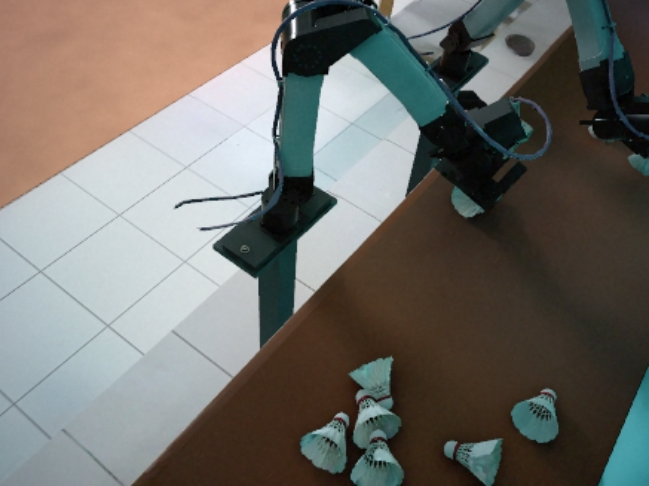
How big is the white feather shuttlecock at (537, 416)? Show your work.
Real size ≈ 6.1 cm
Endpoints: (512, 419), (555, 415)
Size in the image = √((555 − 512)² + (419 − 415)²) = 43 px
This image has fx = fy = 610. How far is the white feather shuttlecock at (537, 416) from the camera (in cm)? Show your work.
Depth = focal length × real size / size in the image = 610 × 6.1 / 43 = 86.5 cm
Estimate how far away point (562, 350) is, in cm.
98.4
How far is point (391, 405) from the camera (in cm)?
87.8
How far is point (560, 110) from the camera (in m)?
1.41
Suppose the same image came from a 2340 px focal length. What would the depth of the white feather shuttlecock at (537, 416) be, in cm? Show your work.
Depth = focal length × real size / size in the image = 2340 × 6.1 / 43 = 332.0 cm
